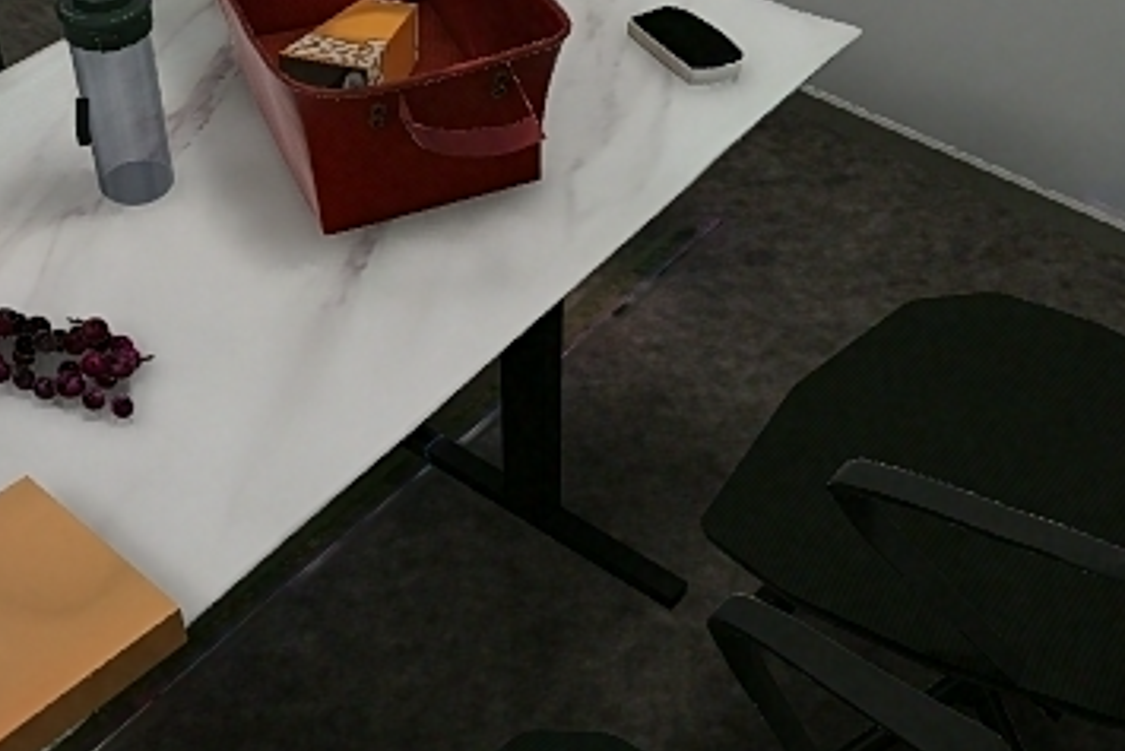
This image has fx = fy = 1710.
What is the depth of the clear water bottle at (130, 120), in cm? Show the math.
Real span ~ 7.8 cm
Edge pixels: (76, 130), (164, 115)
Apparent span = sqrt((164 - 76)**2 + (130 - 115)**2) = 89 px
Depth = focal length * real span / apparent span = 1710 * 7.8 / 89 = 149.9 cm
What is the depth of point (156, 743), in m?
1.96
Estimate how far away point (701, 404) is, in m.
2.38
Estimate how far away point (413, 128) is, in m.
1.38
